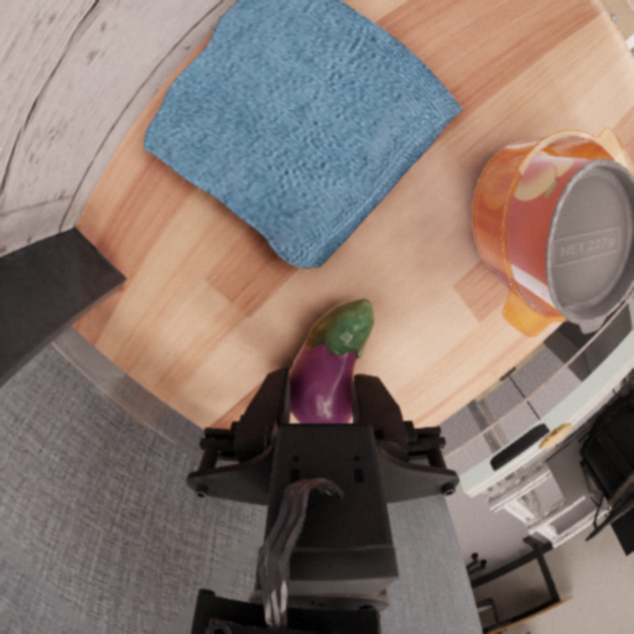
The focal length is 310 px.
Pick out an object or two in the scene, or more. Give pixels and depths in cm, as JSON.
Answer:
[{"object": "blue folded cloth", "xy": [313, 144], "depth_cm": 11.3}]

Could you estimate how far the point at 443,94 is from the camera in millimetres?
101

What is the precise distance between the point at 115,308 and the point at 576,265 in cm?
22.4

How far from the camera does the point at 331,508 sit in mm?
61

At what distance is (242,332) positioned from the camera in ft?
0.527

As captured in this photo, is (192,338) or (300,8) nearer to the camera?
(300,8)

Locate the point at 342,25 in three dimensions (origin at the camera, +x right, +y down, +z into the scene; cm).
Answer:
(1.0, -11.7, 8.7)

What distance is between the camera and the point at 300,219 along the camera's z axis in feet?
0.409

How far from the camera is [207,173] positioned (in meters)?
0.118

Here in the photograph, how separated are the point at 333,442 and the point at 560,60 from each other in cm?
21.3

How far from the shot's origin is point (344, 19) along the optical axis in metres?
0.086

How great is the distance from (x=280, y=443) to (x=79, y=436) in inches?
5.74

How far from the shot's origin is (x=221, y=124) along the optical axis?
108 mm

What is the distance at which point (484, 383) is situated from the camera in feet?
0.587

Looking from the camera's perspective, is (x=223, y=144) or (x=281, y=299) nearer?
(x=223, y=144)

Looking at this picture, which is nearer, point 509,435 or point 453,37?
point 453,37

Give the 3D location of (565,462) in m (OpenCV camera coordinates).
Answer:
(0.255, 0.149, 0.226)

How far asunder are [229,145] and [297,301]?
8.0 cm
